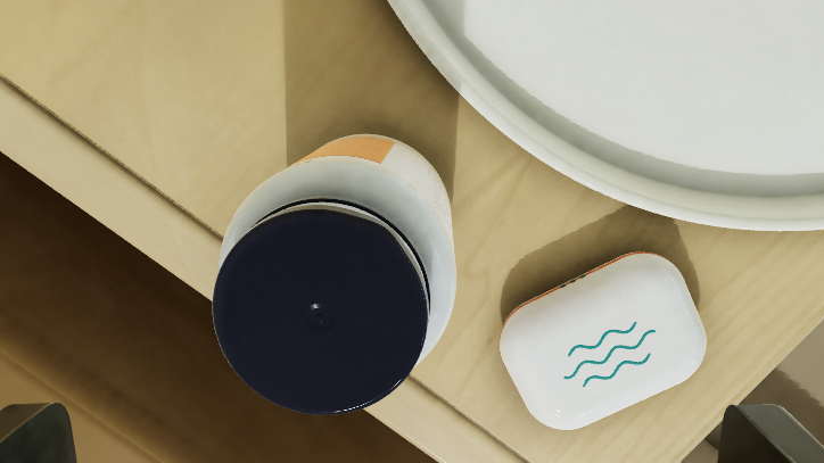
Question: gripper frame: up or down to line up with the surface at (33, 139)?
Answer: up

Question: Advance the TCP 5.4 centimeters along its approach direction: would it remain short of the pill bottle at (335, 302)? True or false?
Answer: False.

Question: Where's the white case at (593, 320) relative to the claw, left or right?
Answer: right

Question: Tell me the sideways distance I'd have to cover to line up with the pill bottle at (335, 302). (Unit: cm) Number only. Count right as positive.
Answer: -1.3

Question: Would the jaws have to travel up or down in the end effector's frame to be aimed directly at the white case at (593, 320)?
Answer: down

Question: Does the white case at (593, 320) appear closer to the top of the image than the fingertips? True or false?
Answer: True.

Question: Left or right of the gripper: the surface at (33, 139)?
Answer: left

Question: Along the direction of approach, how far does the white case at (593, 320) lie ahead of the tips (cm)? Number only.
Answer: 10.9

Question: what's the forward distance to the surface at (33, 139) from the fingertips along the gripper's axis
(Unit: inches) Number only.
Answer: 5.1

